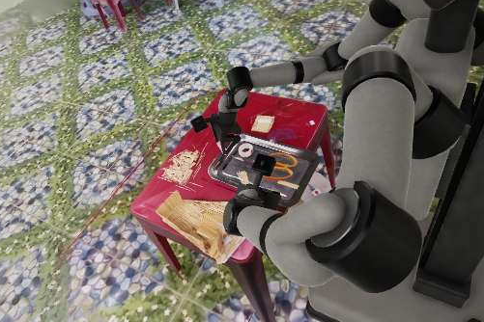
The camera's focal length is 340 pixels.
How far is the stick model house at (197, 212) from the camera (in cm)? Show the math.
Real span ~ 24.8 cm
Opposite edges: (173, 193), (238, 245)
Span in pixels = sqrt((238 - 173)**2 + (245 - 193)**2) = 83 px
Depth = focal length * real span / span in pixels = 340 * 24.8 / 83 = 101.6 cm
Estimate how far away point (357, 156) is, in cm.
34.4
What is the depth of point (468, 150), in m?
0.626
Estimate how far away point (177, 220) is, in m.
0.994
